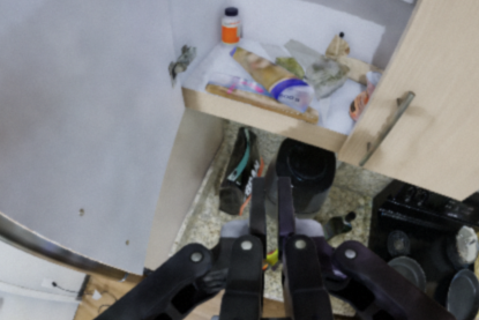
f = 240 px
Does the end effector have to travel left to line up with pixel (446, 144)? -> no
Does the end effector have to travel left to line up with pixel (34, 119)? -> yes
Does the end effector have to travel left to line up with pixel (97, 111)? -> yes
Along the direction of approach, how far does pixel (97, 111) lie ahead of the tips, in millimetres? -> 112 millimetres
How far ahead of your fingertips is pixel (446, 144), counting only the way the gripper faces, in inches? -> 9.2 inches
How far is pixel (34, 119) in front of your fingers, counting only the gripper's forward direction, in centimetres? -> 2.4 centimetres
